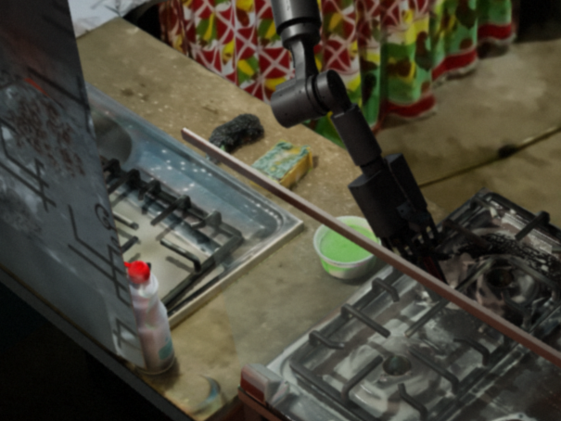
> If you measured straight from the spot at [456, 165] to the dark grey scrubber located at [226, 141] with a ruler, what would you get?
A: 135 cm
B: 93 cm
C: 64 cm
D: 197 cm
A
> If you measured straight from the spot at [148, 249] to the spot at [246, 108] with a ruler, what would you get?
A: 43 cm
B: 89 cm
A
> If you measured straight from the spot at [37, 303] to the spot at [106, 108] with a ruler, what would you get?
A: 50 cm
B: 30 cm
A
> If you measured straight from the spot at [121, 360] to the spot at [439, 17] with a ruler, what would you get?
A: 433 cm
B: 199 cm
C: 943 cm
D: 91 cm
B
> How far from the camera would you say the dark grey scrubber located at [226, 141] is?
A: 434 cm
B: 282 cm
B
